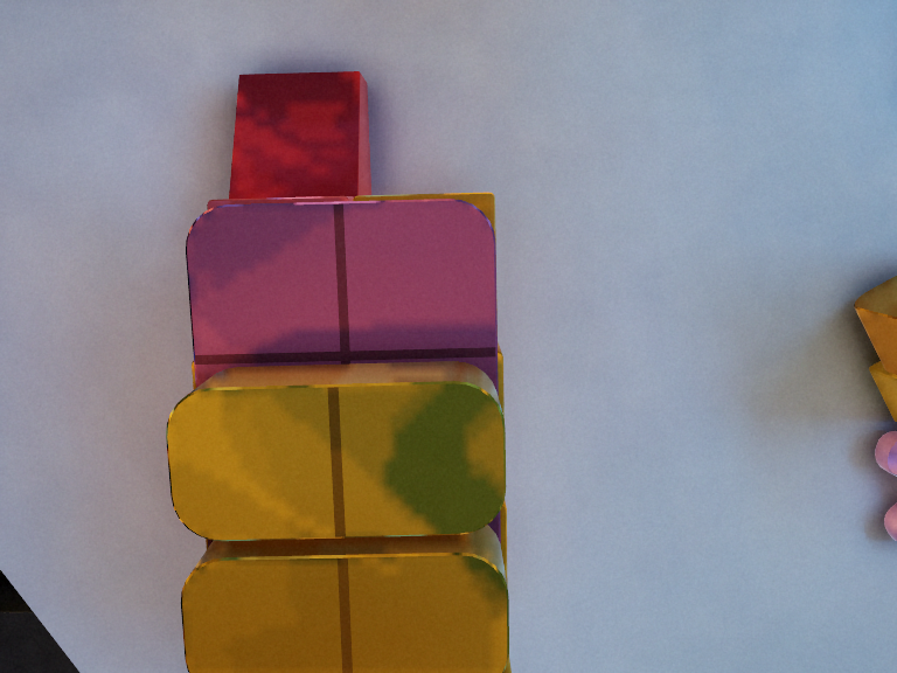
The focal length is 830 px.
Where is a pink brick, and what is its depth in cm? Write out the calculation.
Position in the image: (249, 252)
Edges: (188, 233), (496, 233)
Apparent size = 496 - 188 = 308 px
True size ≈ 5.9 cm
Depth = focal length × true size / apparent size = 830 × 5.9 / 308 = 15.9 cm
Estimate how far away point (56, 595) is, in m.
0.252
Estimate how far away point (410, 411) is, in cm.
14.4
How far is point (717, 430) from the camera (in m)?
0.245
